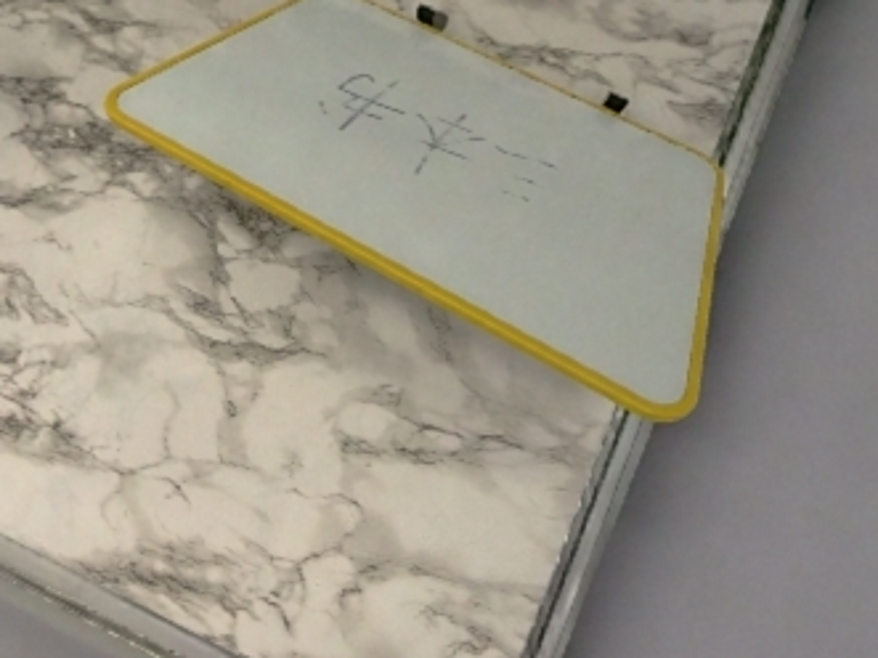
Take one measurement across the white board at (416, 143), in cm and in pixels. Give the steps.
Physical span ≈ 29.8 cm
Edge pixels: (218, 34), (707, 305)
Span in the image = sqrt((707 - 218)^2 + (305 - 34)^2) = 559 px
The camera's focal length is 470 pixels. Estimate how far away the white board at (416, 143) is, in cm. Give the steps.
Distance = focal length * physical span / span in the image = 470 * 29.8 / 559 = 25.1 cm
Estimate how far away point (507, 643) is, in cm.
31.4
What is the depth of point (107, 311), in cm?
36.2
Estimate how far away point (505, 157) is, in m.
0.257
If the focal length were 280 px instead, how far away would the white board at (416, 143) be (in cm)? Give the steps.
Distance = focal length * physical span / span in the image = 280 * 29.8 / 559 = 14.9 cm
